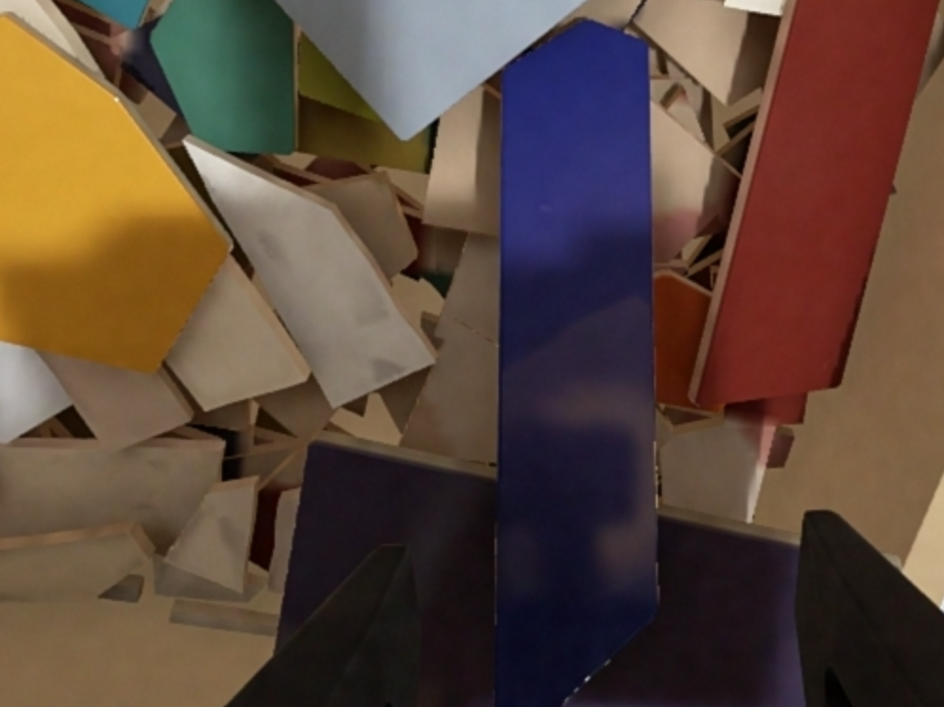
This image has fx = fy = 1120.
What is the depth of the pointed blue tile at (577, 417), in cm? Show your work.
Real span ~ 9.7 cm
Edge pixels: (574, 693), (583, 20)
Span in the image = sqrt((583 - 574)**2 + (693 - 20)**2) = 673 px
Depth = focal length * real span / span in the image = 1120 * 9.7 / 673 = 16.1 cm
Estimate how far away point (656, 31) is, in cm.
19.2
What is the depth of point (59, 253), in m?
0.19
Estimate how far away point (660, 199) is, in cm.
20.5
